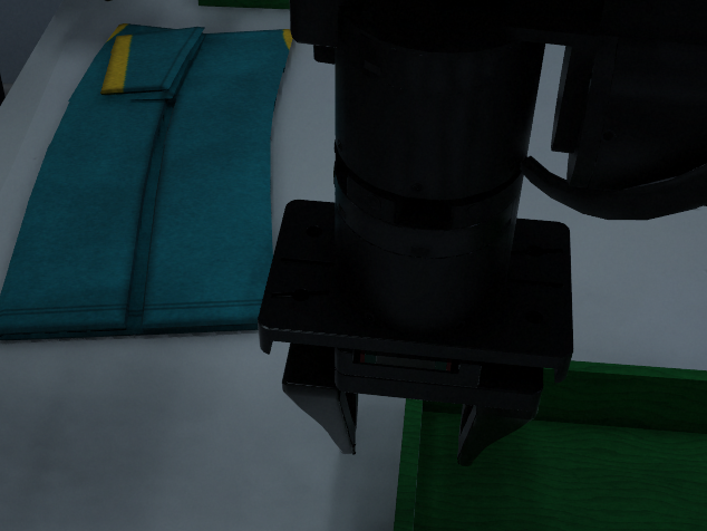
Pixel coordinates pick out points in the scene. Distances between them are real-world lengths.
Query: How far would I have to move to get from the point at [567, 279] to the point at [406, 46] in a straight line? Reply in plain English.
Result: Around 12.1 cm.
Query: Depth estimate for the point at [567, 279], please. Reply in plain English.
Result: Roughly 35.2 cm.
Query: Guess how far the point at [108, 436] is from the lens. Reply in plain English.
Result: That's 53.1 cm.
Query: Estimate how far from the lens the point at [242, 182] is. Reply in plain English.
Result: 72.0 cm.
Query: Quick one: depth of the point at [182, 264]? Reply in plain English.
Result: Maybe 63.9 cm.
Query: Straight-line distance, the point at [426, 358] to the point at [108, 436]? Reply in plain English.
Result: About 25.2 cm, straight-line.
Query: Where along the depth axis is the point at [630, 195], counting from the camera? Reply in plain English.
Result: That's 27.6 cm.
